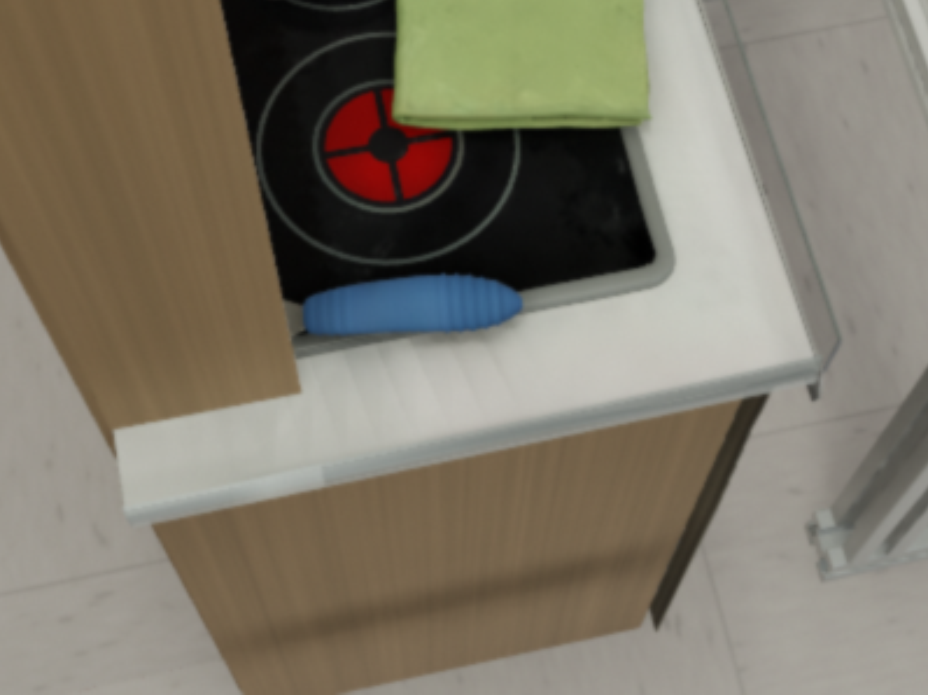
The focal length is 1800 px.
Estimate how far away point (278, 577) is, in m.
0.880
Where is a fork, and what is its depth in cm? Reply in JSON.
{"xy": [476, 302], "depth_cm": 69.1}
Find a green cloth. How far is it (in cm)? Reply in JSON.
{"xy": [535, 59], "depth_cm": 74.1}
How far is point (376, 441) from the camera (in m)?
0.688
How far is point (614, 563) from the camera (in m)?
1.007
